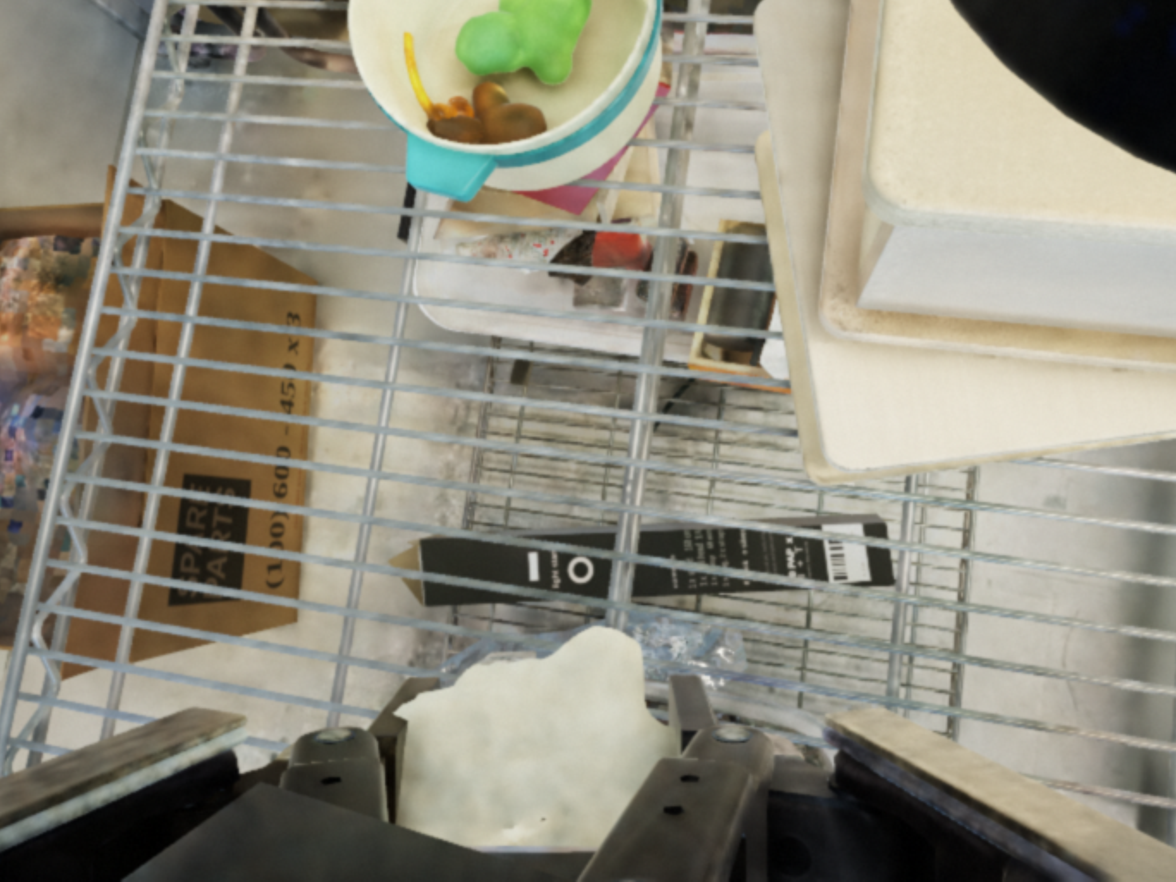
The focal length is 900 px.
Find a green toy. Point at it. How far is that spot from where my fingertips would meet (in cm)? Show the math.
Where the fingertips would meet: pixel (555, 726), depth: about 17.5 cm
Green toy: pixel (516, 31), depth: about 38.1 cm
Ahead = object depth - fingertip depth = 38.1 - 17.5 = 20.6 cm
Right of the fingertips: about -3.1 cm
Down from the fingertips: about -21.7 cm
Distance = sqrt(ahead^2 + right^2 + down^2) = sqrt(20.6^2 + (-3.1)^2 + (-21.7)^2) = 30.1 cm
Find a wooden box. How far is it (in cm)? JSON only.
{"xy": [968, 422], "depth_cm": 25.2}
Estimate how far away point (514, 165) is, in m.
0.352
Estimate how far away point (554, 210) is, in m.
0.702
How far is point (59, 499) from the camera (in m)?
0.411
